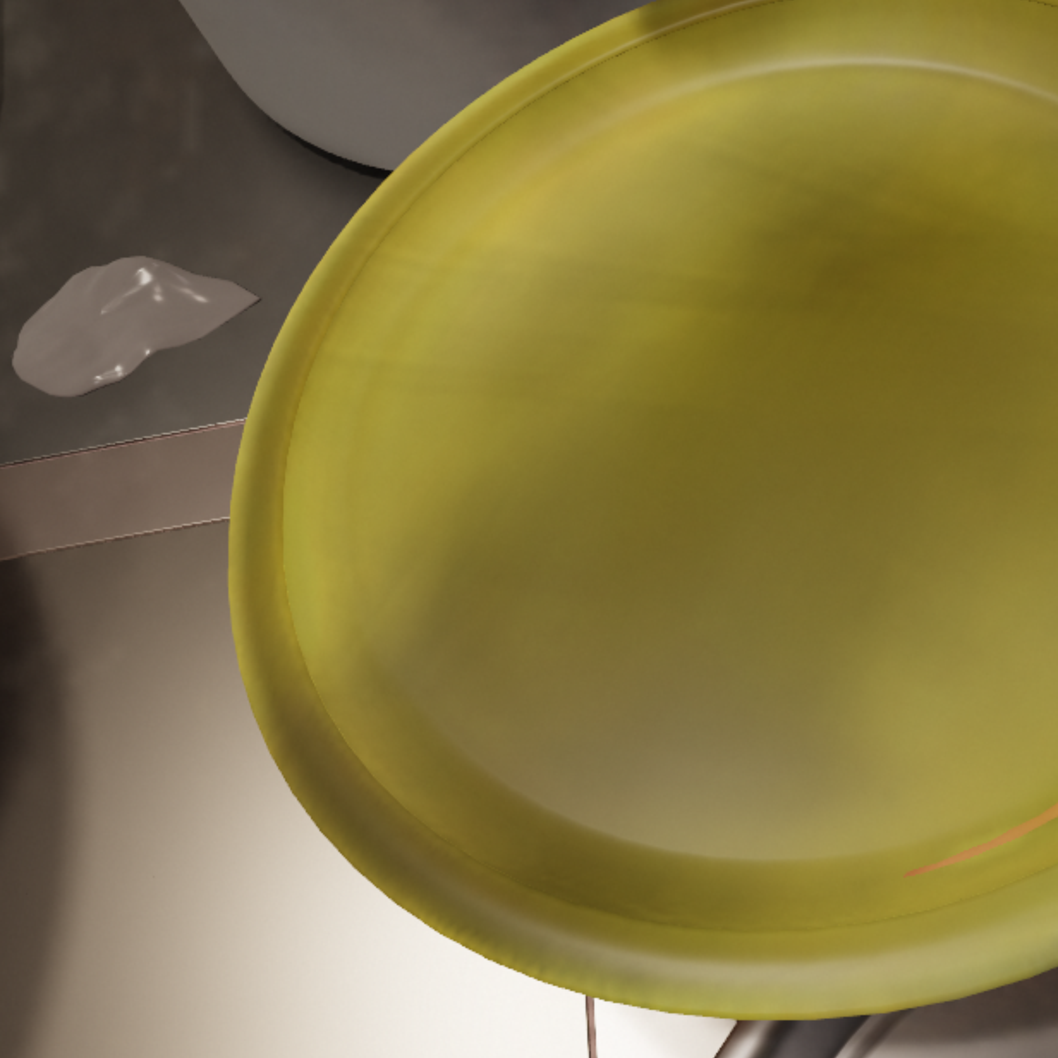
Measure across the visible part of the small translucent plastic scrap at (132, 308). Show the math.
Real span ~ 7.7 cm
Opposite edges: (15, 371), (197, 274)
Span in pixels = sqrt((197 - 15)**2 + (371 - 274)**2) = 206 px
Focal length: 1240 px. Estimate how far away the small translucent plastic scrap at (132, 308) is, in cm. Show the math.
Distance from the camera = focal length * real span / span in pixels = 1240 * 7.7 / 206 = 46.3 cm
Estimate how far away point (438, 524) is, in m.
0.279
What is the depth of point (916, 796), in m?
0.222
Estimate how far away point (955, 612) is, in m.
0.237
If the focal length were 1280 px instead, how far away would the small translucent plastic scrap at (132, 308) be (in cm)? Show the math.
Distance from the camera = focal length * real span / span in pixels = 1280 * 7.7 / 206 = 47.8 cm
